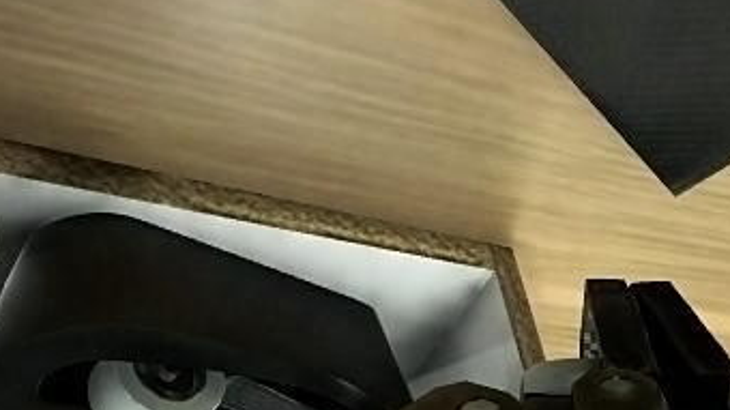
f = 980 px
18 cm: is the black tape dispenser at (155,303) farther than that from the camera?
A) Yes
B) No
A) Yes
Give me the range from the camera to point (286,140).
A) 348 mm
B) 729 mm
A) 348 mm
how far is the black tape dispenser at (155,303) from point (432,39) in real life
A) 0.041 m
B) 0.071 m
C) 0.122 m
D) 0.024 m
C) 0.122 m
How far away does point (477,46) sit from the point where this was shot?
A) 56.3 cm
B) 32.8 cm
B) 32.8 cm
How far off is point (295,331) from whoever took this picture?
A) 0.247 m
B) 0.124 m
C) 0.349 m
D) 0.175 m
C) 0.349 m
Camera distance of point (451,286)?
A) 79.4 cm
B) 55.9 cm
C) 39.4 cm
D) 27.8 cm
C) 39.4 cm
